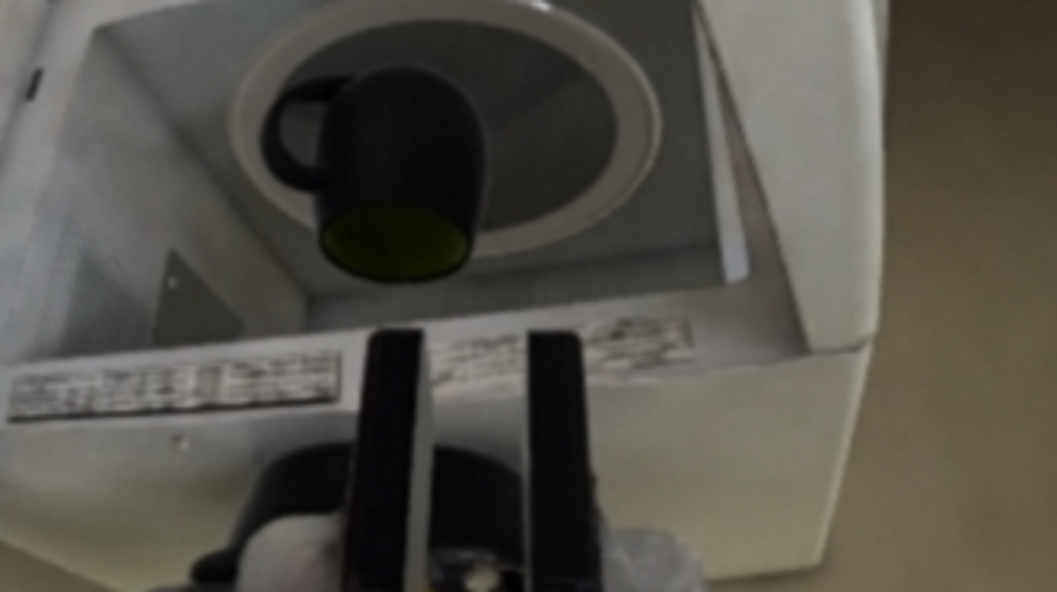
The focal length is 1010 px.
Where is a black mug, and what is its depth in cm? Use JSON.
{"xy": [399, 125], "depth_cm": 53.6}
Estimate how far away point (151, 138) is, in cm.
61.1
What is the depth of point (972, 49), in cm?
81.7
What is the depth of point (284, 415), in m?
0.383
